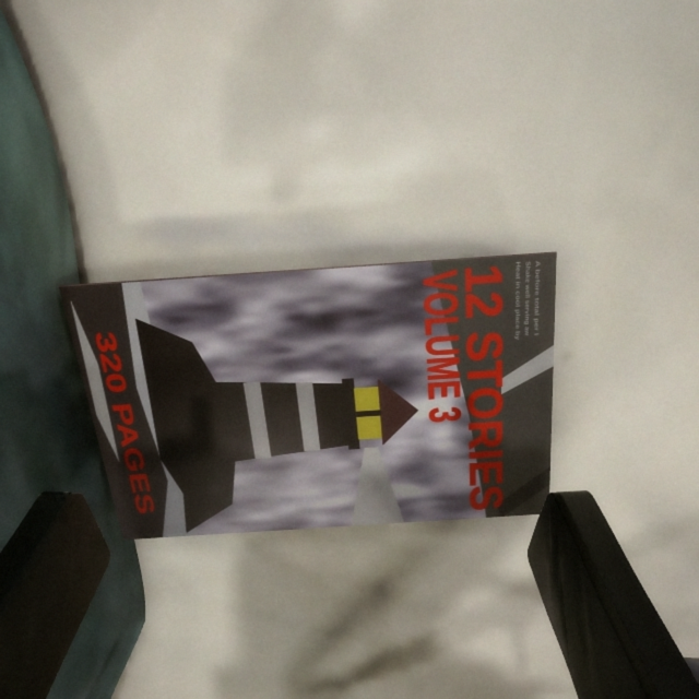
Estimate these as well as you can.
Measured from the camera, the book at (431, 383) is 6.5 inches away.
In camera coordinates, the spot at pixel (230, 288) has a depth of 6.2 inches.
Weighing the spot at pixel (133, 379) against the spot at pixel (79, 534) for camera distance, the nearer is the spot at pixel (79, 534).
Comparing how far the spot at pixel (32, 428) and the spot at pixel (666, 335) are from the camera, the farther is the spot at pixel (666, 335).
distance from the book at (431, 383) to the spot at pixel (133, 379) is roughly 4.3 inches
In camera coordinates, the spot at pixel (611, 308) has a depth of 7.5 inches.
